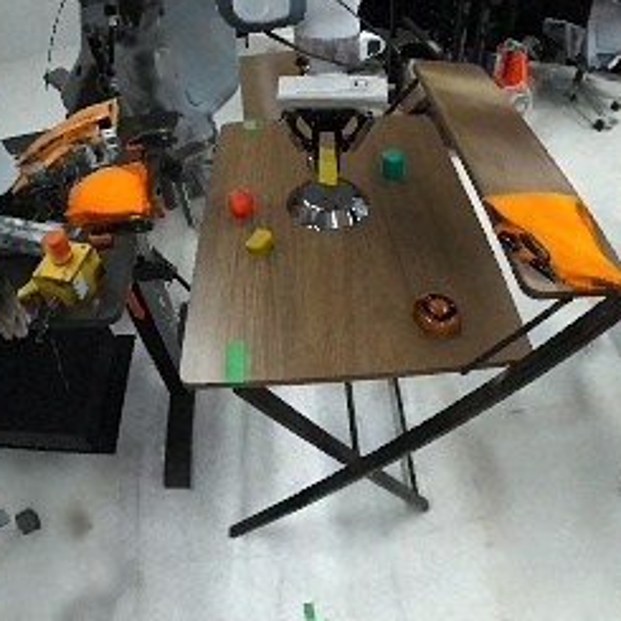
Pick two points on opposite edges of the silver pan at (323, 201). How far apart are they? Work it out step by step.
Real size ≈ 11.8 cm
Edge pixels: (296, 185), (357, 221)
Size in the image = √((357 − 296)² + (221 − 185)²) = 71 px
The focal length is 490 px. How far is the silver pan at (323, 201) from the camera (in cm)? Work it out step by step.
Depth = focal length × real size / size in the image = 490 × 11.8 / 71 = 81.4 cm
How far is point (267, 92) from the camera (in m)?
2.165
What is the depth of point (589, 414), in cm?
126.7
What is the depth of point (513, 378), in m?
0.573
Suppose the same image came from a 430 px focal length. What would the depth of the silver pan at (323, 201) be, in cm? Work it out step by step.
Depth = focal length × real size / size in the image = 430 × 11.8 / 71 = 71.5 cm
